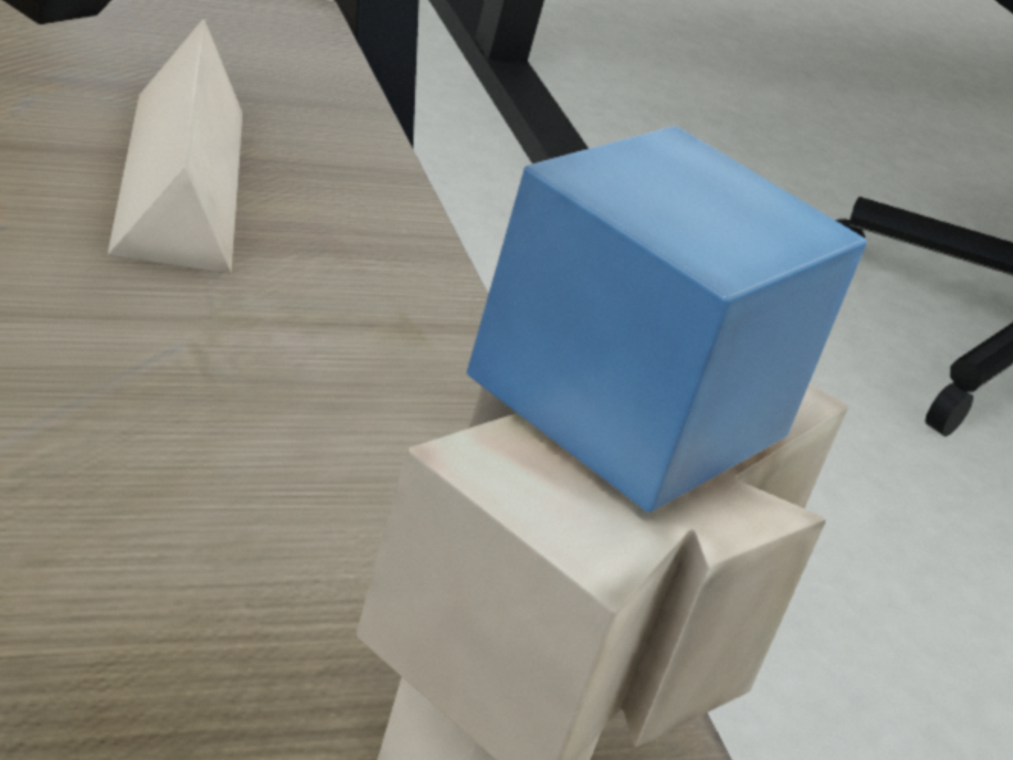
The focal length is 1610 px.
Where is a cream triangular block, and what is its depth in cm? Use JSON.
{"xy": [192, 157], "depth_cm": 34.6}
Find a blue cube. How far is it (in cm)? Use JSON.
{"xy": [643, 319], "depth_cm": 17.7}
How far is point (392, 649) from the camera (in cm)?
19.4
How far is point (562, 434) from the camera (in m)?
0.189
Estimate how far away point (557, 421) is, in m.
0.189
